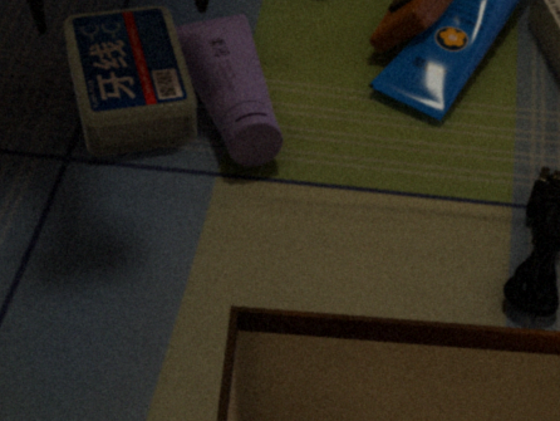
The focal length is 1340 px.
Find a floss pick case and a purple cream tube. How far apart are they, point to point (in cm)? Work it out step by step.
Floss pick case: pixel (129, 67), depth ≈ 68.3 cm
Purple cream tube: pixel (237, 118), depth ≈ 66.4 cm
Gap across the image ≈ 6.5 cm
Depth gap = 68.3 − 66.4 = 1.9 cm
Straight-line distance = √(gap across the image² + depth gap²) = √(6.5² + 1.9²) = 6.8 cm
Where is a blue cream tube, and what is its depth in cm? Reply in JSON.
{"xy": [451, 49], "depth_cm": 74.8}
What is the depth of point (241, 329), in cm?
46.3
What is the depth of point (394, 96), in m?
0.727
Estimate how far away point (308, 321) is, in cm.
46.0
